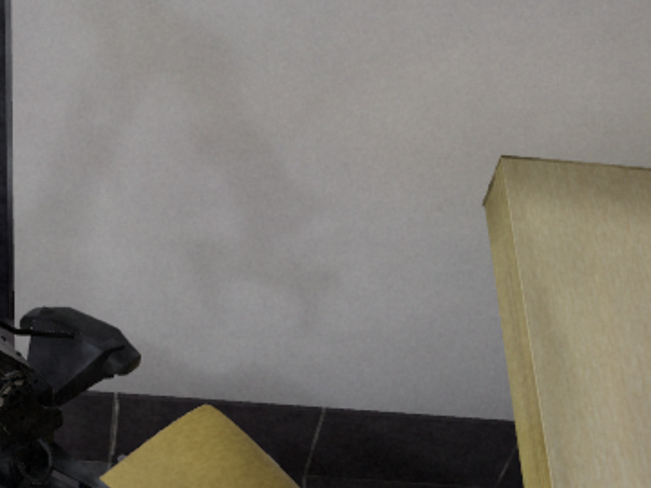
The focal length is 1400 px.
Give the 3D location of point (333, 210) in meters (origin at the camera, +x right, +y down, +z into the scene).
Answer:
(0.009, -0.041, 1.694)

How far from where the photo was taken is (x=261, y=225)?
171.1cm

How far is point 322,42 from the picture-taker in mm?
1483

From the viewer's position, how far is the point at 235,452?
163.9 centimetres

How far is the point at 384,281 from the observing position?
1.80m

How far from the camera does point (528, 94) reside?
5.099 ft

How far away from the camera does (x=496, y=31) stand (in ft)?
4.86

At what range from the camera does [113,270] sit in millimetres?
1770

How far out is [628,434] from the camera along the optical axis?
140.9 cm

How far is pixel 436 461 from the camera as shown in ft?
7.02
